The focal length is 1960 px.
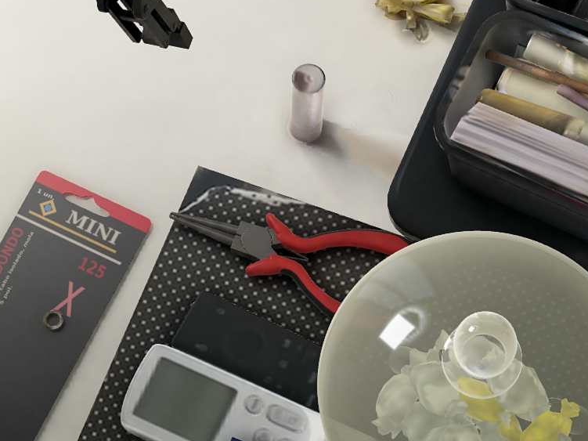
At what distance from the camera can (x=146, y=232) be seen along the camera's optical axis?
1.142m

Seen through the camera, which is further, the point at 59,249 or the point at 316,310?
the point at 59,249

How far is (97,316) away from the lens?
112.5 centimetres

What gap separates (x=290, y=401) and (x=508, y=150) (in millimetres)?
168

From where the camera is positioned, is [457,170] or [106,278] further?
[106,278]

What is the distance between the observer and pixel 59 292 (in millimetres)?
1132

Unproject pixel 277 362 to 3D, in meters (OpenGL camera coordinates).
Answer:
(-0.008, -0.073, -1.008)

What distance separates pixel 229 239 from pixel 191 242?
22 mm

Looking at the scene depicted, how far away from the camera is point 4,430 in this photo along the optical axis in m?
1.105

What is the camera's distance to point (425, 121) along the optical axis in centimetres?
106.8

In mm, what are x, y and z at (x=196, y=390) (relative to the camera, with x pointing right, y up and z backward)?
(-50, -86, -991)

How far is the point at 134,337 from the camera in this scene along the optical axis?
1023 millimetres

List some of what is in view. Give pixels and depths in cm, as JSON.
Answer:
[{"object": "small black basket", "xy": [565, 213], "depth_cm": 100.9}]

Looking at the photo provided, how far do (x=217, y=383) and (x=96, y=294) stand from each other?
16.1cm

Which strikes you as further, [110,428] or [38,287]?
[38,287]

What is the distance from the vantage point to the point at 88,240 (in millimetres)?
1142

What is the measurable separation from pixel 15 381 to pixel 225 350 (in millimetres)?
163

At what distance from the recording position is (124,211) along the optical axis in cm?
114.7
